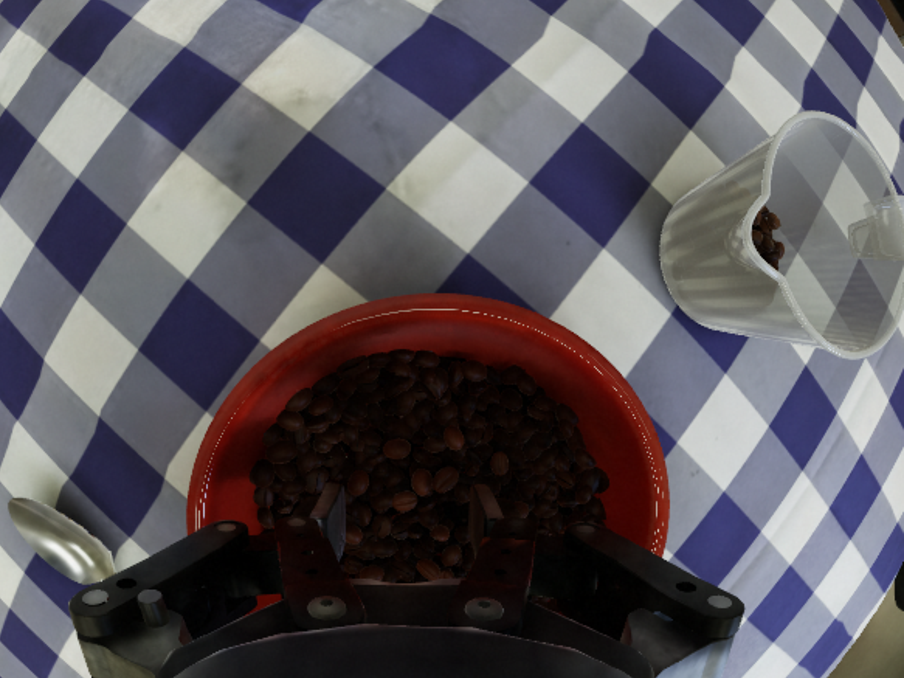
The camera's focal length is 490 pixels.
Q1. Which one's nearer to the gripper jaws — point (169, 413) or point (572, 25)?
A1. Closer one's point (169, 413).

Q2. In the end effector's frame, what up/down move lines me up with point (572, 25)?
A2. Go 212 mm up.

